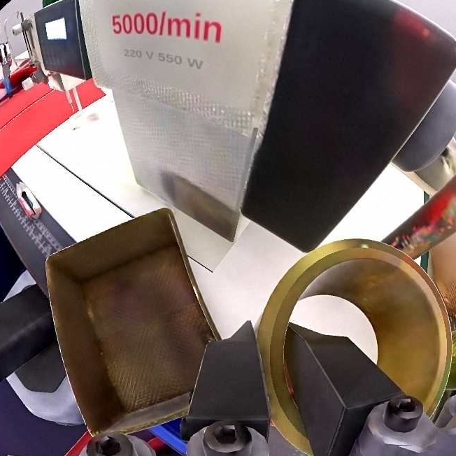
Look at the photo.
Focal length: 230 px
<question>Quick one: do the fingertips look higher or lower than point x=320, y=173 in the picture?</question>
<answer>Lower.</answer>
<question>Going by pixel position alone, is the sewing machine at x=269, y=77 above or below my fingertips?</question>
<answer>Above.</answer>
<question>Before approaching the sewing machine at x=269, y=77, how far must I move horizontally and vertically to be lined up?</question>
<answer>0.2 in right, then 4.3 in up.</answer>
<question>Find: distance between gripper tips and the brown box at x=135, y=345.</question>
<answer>5.7 in.</answer>
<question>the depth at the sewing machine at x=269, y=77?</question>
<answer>3.4 in.</answer>
